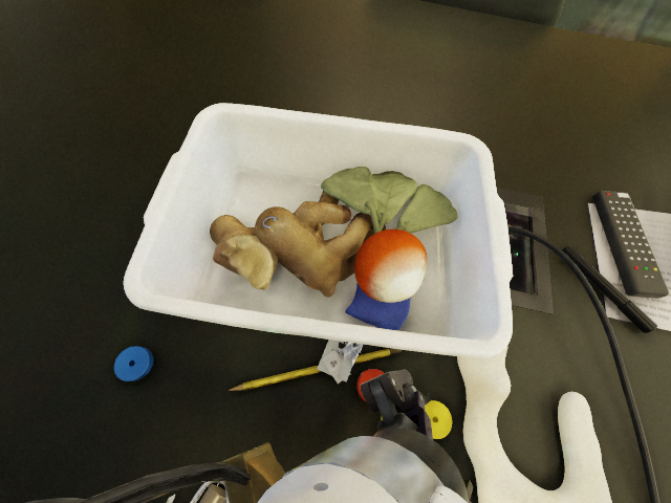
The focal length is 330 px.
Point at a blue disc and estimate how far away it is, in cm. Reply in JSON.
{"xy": [121, 370], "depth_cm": 34.6}
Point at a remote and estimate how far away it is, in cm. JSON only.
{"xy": [640, 256], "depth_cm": 43.6}
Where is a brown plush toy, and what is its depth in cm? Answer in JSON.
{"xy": [319, 270], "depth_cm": 35.7}
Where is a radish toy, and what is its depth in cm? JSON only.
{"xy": [397, 264], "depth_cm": 32.4}
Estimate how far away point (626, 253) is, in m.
0.437
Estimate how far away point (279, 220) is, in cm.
36.5
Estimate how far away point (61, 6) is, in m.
0.658
